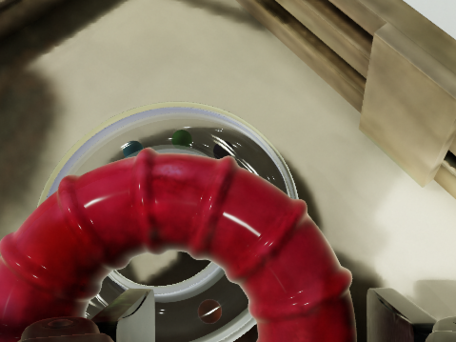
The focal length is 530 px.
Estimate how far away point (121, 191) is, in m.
0.12
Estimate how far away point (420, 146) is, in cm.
15.6
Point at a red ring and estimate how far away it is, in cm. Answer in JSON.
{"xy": [198, 203], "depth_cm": 12.0}
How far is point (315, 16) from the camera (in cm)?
17.0
